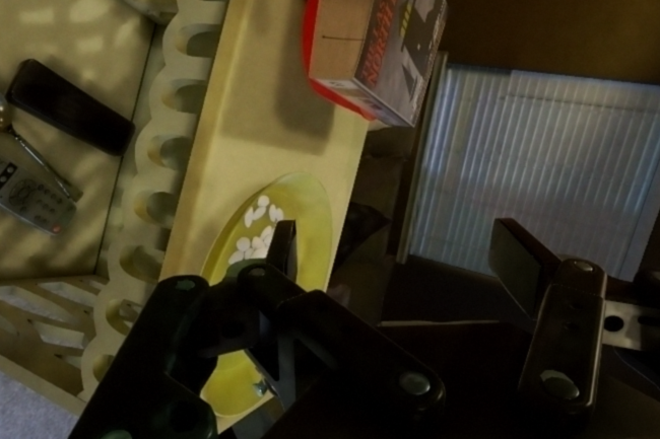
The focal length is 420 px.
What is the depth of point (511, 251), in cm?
14.7
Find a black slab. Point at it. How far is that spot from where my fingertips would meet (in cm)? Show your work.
Where the fingertips would meet: pixel (390, 230), depth ≈ 17.3 cm
Black slab: pixel (52, 102), depth ≈ 46.7 cm
Ahead = object depth - fingertip depth = 46.7 - 17.3 = 29.4 cm
Right of the fingertips ≈ -33.9 cm
Down from the fingertips ≈ -13.0 cm
Distance = √(ahead² + right² + down²) = √(29.4² + (-33.9)² + (-13.0)²) = 46.7 cm
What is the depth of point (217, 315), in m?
0.11
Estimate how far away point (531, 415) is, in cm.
7.0
